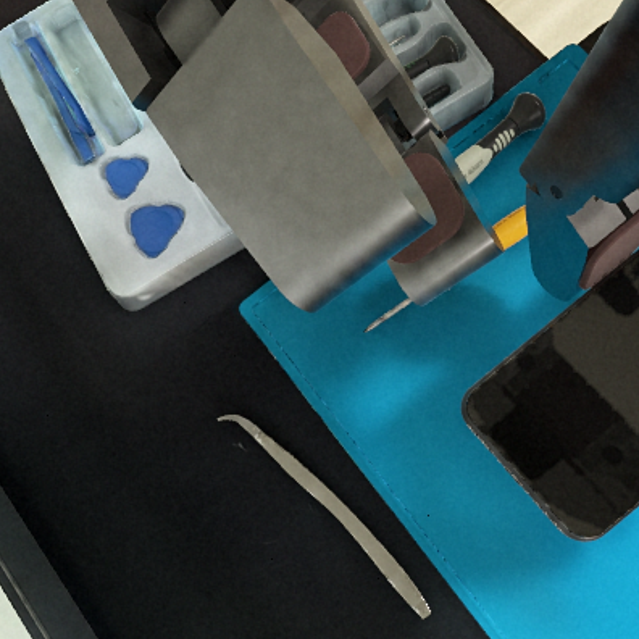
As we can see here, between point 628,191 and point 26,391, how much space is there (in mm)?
298

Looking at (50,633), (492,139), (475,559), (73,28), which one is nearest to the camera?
(50,633)

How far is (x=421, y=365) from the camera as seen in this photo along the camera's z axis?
278 mm

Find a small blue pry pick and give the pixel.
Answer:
[120,171]

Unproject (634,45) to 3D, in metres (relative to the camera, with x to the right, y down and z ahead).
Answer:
(0.064, -0.054, 0.120)

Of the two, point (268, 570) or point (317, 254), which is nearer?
point (317, 254)

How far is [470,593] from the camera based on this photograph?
24.4 centimetres

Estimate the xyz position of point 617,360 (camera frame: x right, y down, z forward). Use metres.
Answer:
(0.105, 0.015, 0.194)

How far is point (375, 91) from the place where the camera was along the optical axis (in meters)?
0.21

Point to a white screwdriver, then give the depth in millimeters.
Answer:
(525, 120), 292 millimeters

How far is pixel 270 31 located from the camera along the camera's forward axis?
107 millimetres

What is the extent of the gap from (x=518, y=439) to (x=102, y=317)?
0.23 meters

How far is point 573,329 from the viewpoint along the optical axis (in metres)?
0.20

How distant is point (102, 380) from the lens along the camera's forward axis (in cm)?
30.2

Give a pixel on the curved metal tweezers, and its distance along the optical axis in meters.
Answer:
(412, 599), 0.246 meters

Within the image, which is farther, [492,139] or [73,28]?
[73,28]

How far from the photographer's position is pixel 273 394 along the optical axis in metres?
0.29

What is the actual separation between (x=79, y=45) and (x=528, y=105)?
257mm

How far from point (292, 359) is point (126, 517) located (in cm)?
12.0

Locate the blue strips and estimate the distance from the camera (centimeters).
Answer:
(81, 141), 32.5 centimeters

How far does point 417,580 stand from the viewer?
251 mm

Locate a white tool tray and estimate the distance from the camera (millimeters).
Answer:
(100, 215), 309 millimeters
